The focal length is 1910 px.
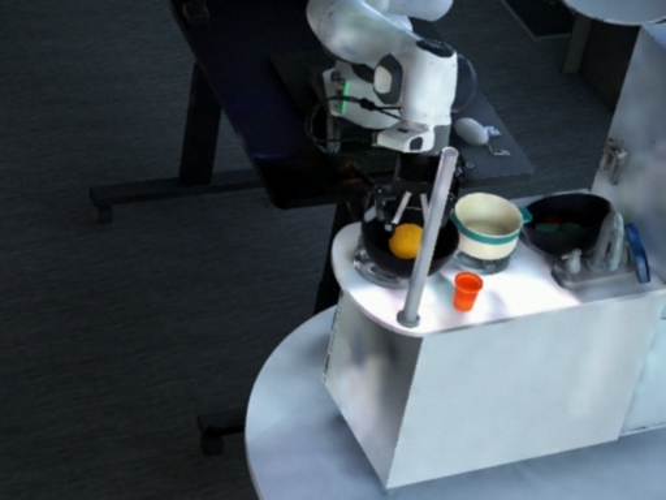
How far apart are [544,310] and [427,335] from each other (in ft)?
0.752

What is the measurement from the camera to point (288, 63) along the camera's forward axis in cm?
433.6

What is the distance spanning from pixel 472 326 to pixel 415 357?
0.367 feet

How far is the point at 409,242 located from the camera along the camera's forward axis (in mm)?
3265

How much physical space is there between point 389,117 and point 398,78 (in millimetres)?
877

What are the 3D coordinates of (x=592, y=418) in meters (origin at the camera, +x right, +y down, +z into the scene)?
(0.488, 0.317, 3.599)

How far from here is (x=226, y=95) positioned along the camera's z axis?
13.857 feet

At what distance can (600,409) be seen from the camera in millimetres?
3590

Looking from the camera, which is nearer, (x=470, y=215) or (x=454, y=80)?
(x=454, y=80)

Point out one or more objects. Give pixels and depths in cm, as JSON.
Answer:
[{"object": "white mouse", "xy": [475, 128], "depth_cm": 421.8}, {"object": "orange container", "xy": [465, 283], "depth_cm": 330.1}, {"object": "cream pot", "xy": [485, 219], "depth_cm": 345.7}, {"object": "blue slab", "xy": [636, 245], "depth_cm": 341.9}]

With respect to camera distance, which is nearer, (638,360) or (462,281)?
(462,281)

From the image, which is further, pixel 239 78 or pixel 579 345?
pixel 239 78

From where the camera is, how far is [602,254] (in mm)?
3395

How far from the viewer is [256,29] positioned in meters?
4.447

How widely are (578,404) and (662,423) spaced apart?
25.8 cm

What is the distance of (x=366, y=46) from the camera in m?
3.448

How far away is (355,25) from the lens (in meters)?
3.438

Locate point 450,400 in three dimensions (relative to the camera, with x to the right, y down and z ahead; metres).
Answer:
(0.208, 0.266, 3.387)
